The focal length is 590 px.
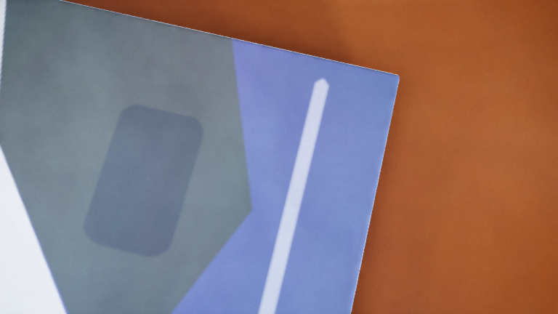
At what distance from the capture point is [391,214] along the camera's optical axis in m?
0.173

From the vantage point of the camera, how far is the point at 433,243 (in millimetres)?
171

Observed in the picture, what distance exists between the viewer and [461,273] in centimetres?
16.9

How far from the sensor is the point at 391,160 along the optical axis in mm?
177

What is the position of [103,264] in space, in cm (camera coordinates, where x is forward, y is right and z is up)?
(13.4, -4.0, -2.5)

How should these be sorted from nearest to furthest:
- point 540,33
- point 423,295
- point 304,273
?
point 304,273, point 423,295, point 540,33

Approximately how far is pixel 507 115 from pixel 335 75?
6.7 cm

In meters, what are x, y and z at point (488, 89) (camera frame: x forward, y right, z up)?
(0.183, 0.065, 0.021)

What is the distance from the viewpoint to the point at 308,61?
14.7 centimetres

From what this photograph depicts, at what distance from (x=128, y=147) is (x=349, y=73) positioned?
5.7 cm

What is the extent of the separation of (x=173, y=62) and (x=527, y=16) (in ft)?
0.381

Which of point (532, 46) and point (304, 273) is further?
point (532, 46)

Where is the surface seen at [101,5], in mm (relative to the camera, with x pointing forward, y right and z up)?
(192, -58, 49)

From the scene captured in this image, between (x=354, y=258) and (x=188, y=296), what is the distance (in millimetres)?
38

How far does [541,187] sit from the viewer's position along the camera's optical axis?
175mm

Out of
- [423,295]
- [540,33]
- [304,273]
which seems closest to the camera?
[304,273]

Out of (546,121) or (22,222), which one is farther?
(546,121)

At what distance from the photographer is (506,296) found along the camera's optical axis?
16.7 centimetres

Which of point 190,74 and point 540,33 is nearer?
point 190,74

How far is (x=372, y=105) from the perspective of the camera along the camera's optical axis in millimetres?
143

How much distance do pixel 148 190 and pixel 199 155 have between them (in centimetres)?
1.4

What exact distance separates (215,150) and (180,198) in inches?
0.55

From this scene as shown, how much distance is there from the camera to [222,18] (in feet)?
0.624
